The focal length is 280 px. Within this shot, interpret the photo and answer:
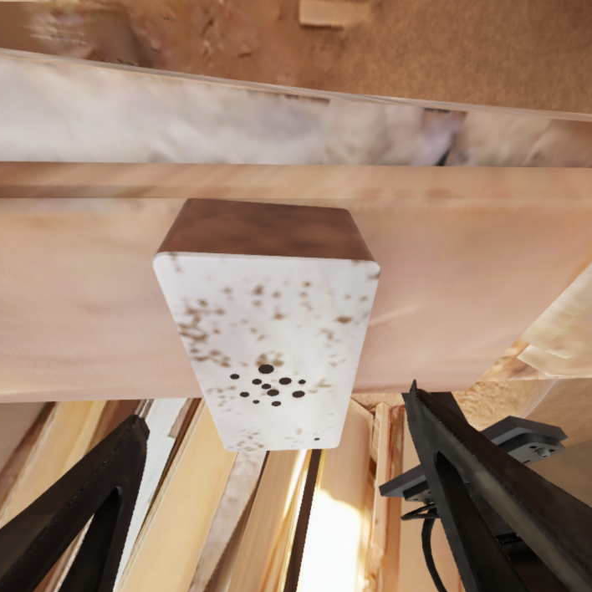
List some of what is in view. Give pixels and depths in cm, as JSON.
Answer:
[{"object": "white speckled block", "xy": [266, 355], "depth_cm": 9.7}]

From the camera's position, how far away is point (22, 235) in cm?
9.9

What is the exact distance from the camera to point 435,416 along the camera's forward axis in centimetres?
8.3

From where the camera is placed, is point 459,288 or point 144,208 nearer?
point 144,208

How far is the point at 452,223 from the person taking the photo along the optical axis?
0.11 meters

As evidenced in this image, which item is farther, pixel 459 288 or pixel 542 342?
pixel 542 342

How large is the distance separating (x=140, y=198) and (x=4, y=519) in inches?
23.42

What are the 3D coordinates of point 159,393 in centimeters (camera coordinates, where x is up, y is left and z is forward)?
(-6.0, 8.3, 16.9)

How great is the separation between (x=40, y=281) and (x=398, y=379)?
0.19 m

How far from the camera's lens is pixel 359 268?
0.249 feet

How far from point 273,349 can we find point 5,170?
11.5cm

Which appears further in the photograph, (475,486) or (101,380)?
(101,380)

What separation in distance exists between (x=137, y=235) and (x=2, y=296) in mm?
68

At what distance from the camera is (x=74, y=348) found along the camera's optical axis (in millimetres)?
138

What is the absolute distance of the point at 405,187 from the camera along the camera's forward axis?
0.11 m

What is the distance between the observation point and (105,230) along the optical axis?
0.10 meters

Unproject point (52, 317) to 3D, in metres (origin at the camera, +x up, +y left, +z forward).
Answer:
(-0.010, 0.108, 0.124)

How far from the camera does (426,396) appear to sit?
0.304 feet
